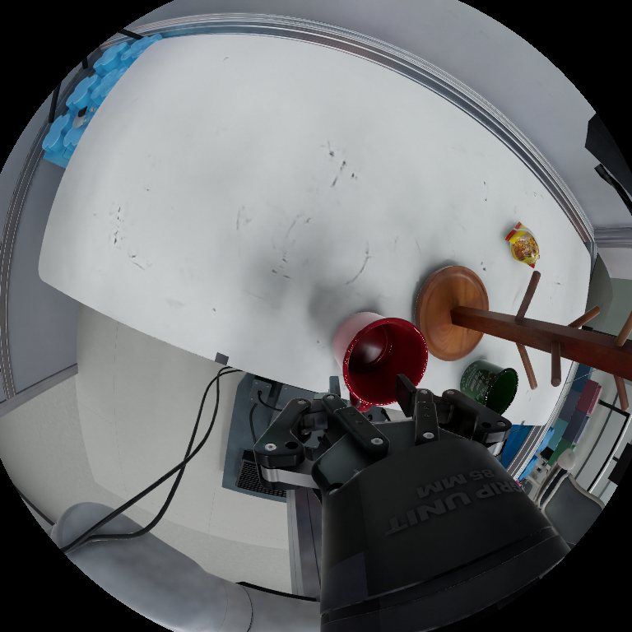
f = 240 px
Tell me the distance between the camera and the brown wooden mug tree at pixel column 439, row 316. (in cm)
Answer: 31.7cm.
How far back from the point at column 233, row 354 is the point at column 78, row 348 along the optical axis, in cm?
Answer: 45.1cm.
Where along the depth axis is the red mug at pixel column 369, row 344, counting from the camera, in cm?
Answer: 32.5cm.
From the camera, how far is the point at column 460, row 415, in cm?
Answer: 13.3cm.
